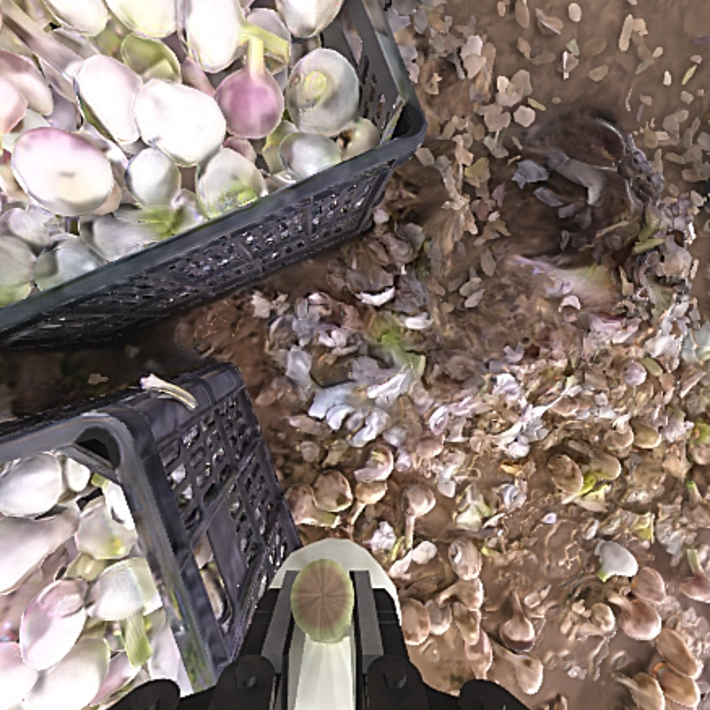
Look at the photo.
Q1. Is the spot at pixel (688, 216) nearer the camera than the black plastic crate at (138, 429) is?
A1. No

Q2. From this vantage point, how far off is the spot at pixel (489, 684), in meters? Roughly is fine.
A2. Roughly 0.07 m

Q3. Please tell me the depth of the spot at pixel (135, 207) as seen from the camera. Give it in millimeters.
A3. Roughly 281 mm

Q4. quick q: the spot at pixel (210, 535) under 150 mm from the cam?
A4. No

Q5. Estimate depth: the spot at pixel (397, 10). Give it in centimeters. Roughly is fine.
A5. Roughly 39 cm

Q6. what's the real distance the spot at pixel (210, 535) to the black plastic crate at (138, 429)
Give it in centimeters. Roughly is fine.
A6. Roughly 11 cm

